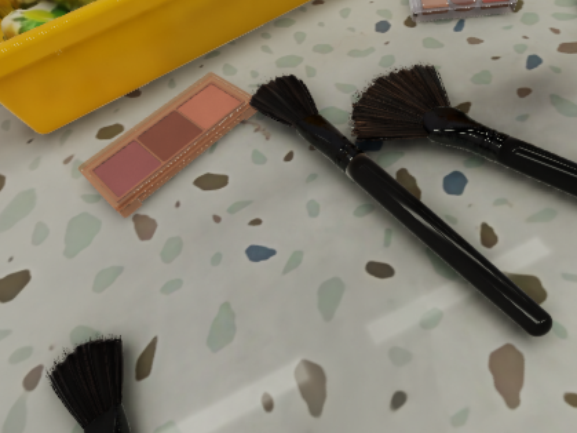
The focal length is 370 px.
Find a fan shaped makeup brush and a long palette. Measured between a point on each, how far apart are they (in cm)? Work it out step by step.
Fan shaped makeup brush: pixel (419, 105), depth: about 21.0 cm
Long palette: pixel (165, 152), depth: about 21.5 cm
Gap across the image: about 14.8 cm
Depth gap = 21.5 - 21.0 = 0.5 cm
Total distance = sqrt(gap across the image^2 + depth gap^2) = sqrt(14.8^2 + 0.5^2) = 14.8 cm
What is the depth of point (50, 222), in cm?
21.1
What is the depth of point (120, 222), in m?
0.20
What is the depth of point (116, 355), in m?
0.15
